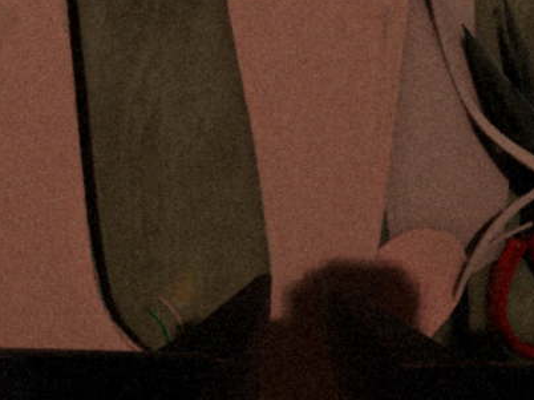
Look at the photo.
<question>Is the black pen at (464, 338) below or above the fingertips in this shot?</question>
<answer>below</answer>
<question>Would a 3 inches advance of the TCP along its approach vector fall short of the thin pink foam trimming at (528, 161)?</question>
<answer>no</answer>
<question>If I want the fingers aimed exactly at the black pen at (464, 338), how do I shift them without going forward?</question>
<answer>right: 4.2 inches, down: 2.7 inches</answer>
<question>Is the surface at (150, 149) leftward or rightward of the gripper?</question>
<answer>left</answer>
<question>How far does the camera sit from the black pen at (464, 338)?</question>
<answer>about 7.4 inches</answer>
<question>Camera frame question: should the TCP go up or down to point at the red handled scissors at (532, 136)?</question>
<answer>up</answer>
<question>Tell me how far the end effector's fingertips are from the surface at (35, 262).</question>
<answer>about 5.3 inches</answer>
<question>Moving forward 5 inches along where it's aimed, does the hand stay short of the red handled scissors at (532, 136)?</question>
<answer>no</answer>
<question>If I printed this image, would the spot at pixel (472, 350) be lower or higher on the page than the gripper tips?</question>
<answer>lower</answer>
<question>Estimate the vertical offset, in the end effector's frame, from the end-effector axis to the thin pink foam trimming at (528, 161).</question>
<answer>up: 1.5 inches</answer>
